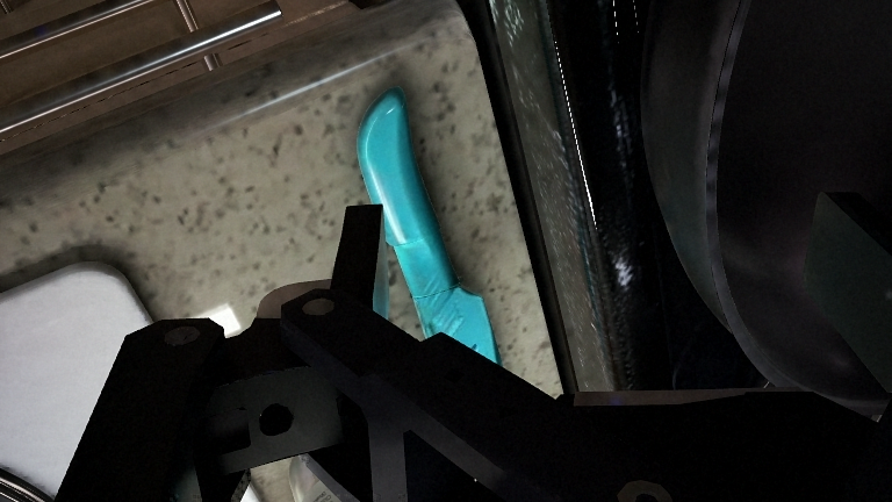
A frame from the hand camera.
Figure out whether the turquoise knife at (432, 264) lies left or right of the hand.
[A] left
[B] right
A
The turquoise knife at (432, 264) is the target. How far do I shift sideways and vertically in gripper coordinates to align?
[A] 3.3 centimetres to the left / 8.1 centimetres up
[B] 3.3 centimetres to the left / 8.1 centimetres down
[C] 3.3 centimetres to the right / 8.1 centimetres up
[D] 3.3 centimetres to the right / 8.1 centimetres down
B
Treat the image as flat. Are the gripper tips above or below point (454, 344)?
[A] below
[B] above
B
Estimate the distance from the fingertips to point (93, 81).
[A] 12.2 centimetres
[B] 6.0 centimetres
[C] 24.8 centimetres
C
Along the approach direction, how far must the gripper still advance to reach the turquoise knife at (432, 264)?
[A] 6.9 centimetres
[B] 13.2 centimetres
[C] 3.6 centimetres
B
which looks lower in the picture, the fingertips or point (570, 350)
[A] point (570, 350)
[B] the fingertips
A
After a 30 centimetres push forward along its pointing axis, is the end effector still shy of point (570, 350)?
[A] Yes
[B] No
B
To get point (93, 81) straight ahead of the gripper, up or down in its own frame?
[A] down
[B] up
A
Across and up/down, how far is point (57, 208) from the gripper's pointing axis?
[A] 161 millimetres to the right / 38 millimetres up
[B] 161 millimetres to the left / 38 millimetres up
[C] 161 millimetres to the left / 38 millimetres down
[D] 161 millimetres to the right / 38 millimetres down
C
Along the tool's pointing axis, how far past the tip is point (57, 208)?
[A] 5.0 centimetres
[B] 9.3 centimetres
B
